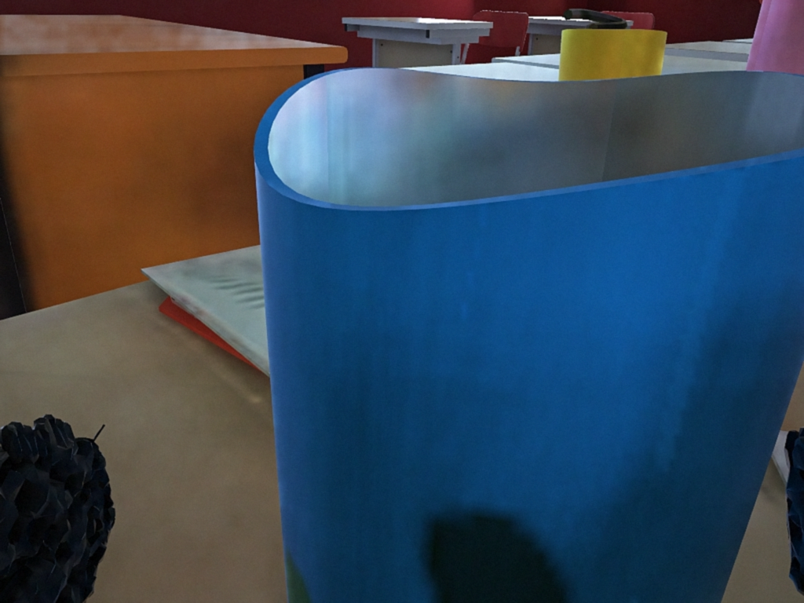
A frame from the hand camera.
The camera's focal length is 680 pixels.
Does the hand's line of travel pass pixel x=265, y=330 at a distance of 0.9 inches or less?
nope
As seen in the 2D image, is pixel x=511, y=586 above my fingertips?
Nope.
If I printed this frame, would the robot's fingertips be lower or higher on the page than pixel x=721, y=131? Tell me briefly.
The robot's fingertips are lower in the frame.
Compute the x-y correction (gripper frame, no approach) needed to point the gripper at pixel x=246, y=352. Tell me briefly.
Shift 2.3 inches left and 0.9 inches down.
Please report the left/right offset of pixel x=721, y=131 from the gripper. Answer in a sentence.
Measured sideways from the fingers, the position of pixel x=721, y=131 is 1.6 inches right.
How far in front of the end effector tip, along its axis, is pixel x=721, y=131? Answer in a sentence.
Only counting the approach direction, pixel x=721, y=131 is forward of the fingertip plane by 0.6 inches.
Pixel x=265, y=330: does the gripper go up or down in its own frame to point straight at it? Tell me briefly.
The gripper should go down.
